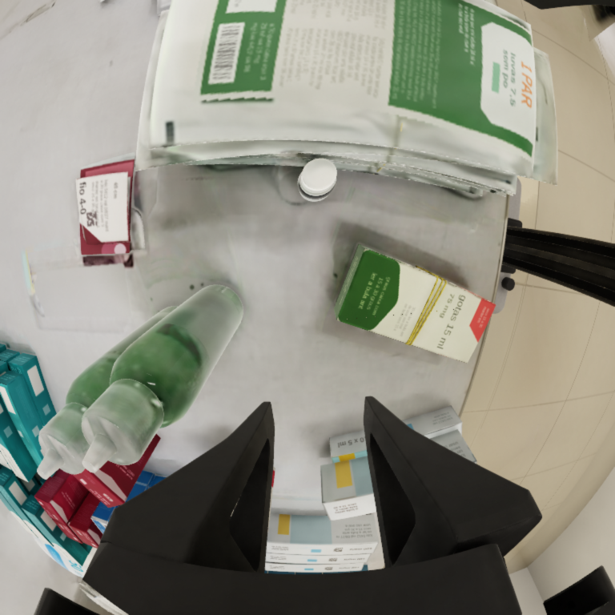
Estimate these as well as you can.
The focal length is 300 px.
The camera depth at the green bottle at (177,358) is 12.8 centimetres.
Depth-wise, of the surface at (412,90) and the surface at (468,451), the nearer is the surface at (412,90).
The distance from the green bottle at (177,358) to the teal box at (66,545) is 47.2 centimetres.
In this photo, of the teal box at (66,545) and the surface at (368,62), the more distant one is the teal box at (66,545).
The camera is separated from the surface at (463,111) by 12.6 centimetres.
Between the surface at (321,466) and the surface at (549,74), the one closer to the camera is the surface at (549,74).
The distance between the lens and the surface at (100,487) is 19.5 centimetres.
